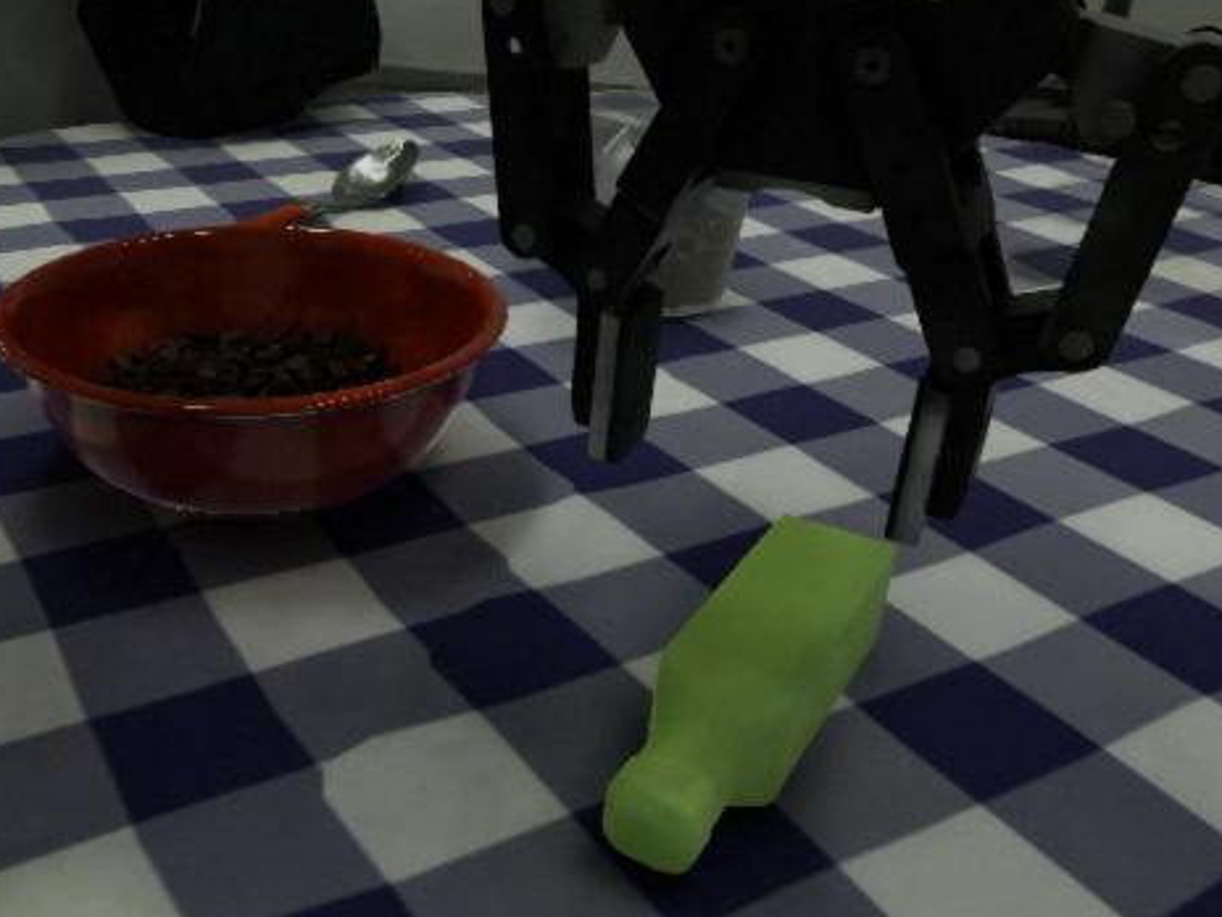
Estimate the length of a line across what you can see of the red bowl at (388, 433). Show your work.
Actual size ≈ 12.9 cm
Edges: (15, 371), (473, 371)
Size in pixels = 473 − 15 = 458 px
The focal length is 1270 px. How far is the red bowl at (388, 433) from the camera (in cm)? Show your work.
Distance from the camera = focal length × actual size ÷ size in pixels = 1270 × 12.9 ÷ 458 = 35.8 cm
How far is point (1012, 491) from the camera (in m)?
0.430
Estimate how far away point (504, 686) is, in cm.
32.6
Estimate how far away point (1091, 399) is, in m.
0.500
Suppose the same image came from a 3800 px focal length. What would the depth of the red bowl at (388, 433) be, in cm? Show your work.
Distance from the camera = focal length × actual size ÷ size in pixels = 3800 × 12.9 ÷ 458 = 107.0 cm
